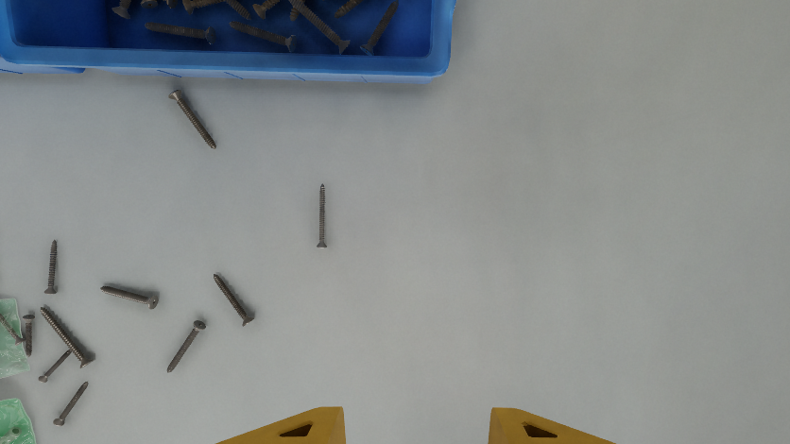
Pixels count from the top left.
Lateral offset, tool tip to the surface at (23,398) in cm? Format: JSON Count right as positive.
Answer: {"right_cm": -21.0}
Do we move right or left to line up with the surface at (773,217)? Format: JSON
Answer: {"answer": "right"}
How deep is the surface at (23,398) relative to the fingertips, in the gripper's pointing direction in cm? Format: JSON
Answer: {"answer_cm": 12.0}
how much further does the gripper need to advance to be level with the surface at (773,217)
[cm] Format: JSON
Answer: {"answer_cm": 13.8}
